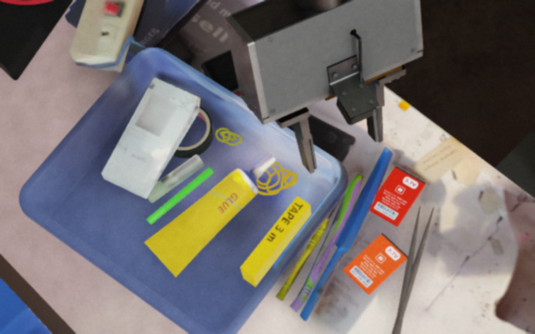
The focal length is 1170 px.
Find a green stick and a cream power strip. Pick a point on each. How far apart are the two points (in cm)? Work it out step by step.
Green stick: pixel (204, 175), depth ≈ 113.4 cm
Cream power strip: pixel (104, 37), depth ≈ 114.8 cm
Offset in the image plane ≈ 16.8 cm
Depth offset = 114.8 − 113.4 = 1.4 cm
Total distance = √(offset in the image plane² + depth offset²) = √(16.8² + 1.4²) = 16.9 cm
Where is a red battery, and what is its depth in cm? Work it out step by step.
Location: (399, 203)
Edge pixels: (382, 218), (410, 174)
Span in the image = √((410 − 382)² + (218 − 174)²) = 52 px
Real span ≈ 5.2 cm
Depth = focal length × real span ÷ span in the image = 1170 × 5.2 ÷ 52 = 117.0 cm
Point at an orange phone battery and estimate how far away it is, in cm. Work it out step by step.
Location: (384, 261)
Edge pixels: (355, 282), (395, 245)
Span in the image = √((395 − 355)² + (282 − 245)²) = 54 px
Real span ≈ 5.2 cm
Depth = focal length × real span ÷ span in the image = 1170 × 5.2 ÷ 54 = 112.7 cm
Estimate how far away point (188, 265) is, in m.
1.10
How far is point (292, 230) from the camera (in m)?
1.08
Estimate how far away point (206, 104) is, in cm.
115.1
